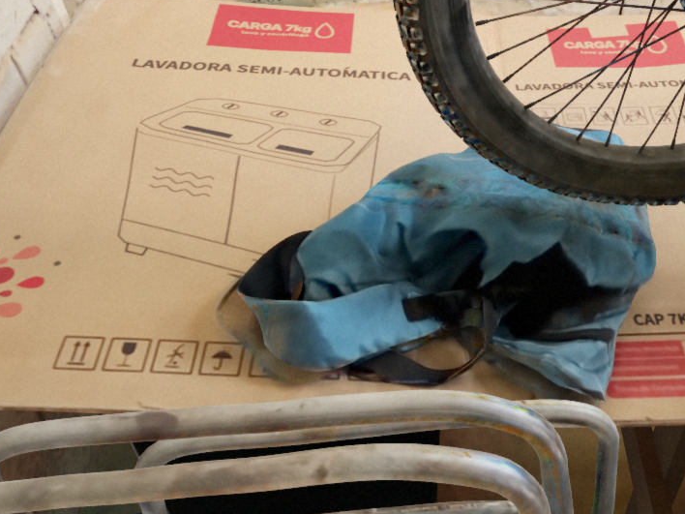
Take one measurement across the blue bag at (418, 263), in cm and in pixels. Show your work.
True size ~ 43.0 cm
Edges: (267, 251), (646, 283)
Size in the image = sqrt((646 - 267)**2 + (283 - 251)**2) = 380 px
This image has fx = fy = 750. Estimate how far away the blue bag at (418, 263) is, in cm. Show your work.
Distance from the camera = focal length * true size / size in the image = 750 * 43.0 / 380 = 84.9 cm
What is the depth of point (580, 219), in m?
0.822
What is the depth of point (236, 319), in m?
0.857
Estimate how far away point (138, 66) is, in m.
1.197
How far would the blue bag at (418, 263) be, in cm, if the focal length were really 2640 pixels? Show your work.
Distance from the camera = focal length * true size / size in the image = 2640 * 43.0 / 380 = 298.7 cm
